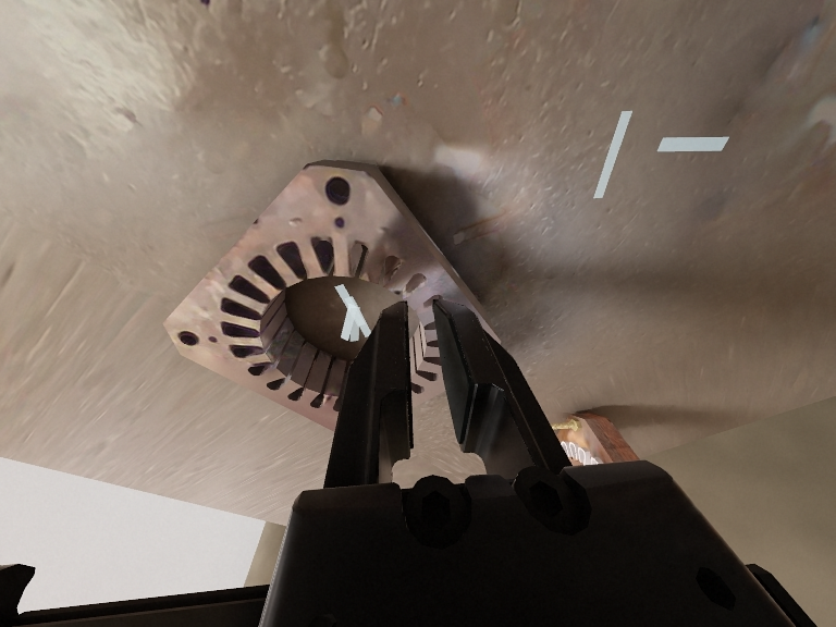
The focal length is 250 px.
The left/right displacement of the white strip near column 628, row 113 relative to the tool tip is 9 cm to the right.
Measured against the claw, the empty stator core near column 253, row 333 lies left.
The axial distance from the jaws to the white strip near column 628, row 113 is 4 cm.
Taken left-right from the claw, the surface at column 574, row 422 is located 14 cm to the right.
